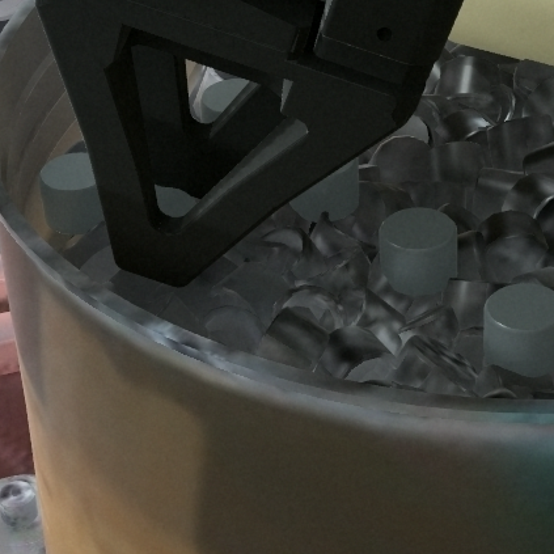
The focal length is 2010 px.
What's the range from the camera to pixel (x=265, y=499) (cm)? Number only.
33.2
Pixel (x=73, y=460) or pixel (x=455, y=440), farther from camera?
pixel (x=73, y=460)
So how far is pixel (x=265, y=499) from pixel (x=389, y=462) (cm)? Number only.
2.6
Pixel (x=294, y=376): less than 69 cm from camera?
yes
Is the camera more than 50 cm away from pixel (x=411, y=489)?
no
